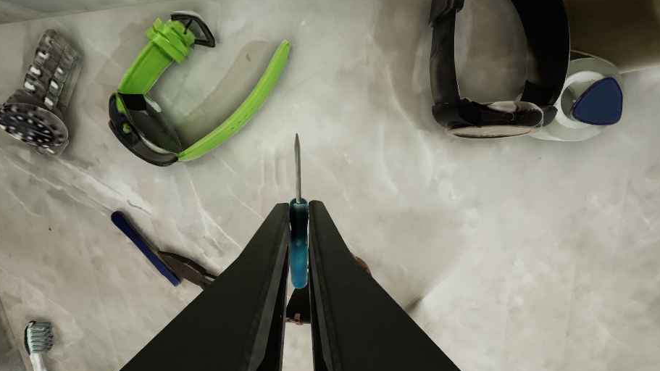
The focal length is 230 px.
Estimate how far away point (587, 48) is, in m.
0.143
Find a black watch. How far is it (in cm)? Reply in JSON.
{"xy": [550, 59], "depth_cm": 13.8}
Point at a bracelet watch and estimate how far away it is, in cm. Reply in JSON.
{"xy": [56, 82], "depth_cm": 16.9}
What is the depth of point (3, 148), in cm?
19.4
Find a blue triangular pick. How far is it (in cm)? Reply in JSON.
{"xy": [599, 96], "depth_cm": 14.2}
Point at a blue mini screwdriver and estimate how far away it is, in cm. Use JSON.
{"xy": [296, 222], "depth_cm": 8.1}
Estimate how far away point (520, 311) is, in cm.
19.4
